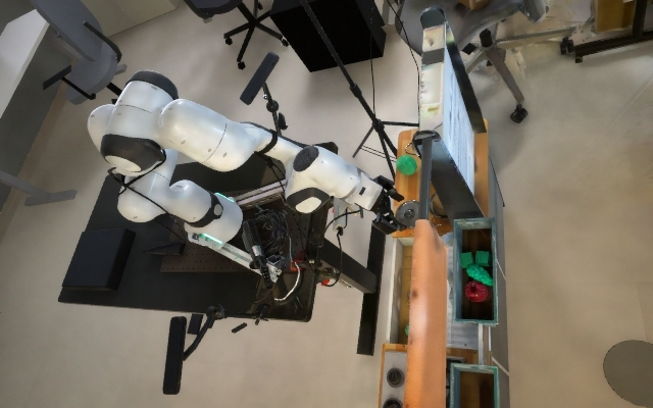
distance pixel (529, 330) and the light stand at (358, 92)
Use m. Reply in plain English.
They're about 1.09 m apart.
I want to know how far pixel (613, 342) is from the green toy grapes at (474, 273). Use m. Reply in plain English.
0.81 m
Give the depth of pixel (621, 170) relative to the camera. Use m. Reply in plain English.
Depth: 1.69 m.
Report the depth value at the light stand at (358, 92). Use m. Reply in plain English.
1.65 m from the camera.
